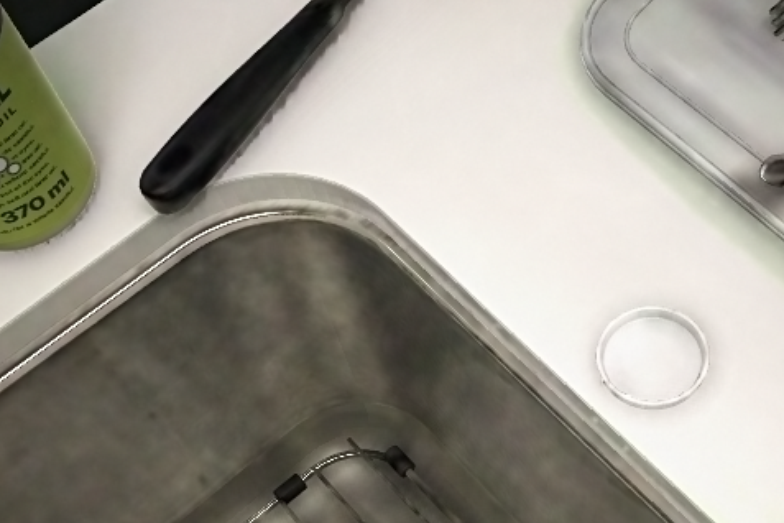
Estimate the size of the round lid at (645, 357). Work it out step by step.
Real size ≈ 4.4 cm
Endpoints: (595, 357), (710, 357)
Apparent size = 710 - 595 = 115 px
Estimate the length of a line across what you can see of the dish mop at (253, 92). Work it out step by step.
Real size ≈ 2.3 cm
Endpoints: (233, 74), (271, 108)
Apparent size = √((271 - 233)² + (108 - 74)²) = 51 px
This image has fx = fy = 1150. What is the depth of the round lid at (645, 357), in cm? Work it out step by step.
Depth = focal length × real size / apparent size = 1150 × 4.4 / 115 = 44.0 cm
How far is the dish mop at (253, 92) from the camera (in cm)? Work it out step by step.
Depth = focal length × real size / apparent size = 1150 × 2.3 / 51 = 51.9 cm
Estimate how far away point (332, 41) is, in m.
0.547
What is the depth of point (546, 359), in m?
0.457
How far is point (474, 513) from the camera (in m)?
0.673
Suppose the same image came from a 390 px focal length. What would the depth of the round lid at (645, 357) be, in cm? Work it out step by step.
Depth = focal length × real size / apparent size = 390 × 4.4 / 115 = 14.9 cm
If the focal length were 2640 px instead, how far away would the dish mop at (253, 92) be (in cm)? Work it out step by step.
Depth = focal length × real size / apparent size = 2640 × 2.3 / 51 = 119.1 cm
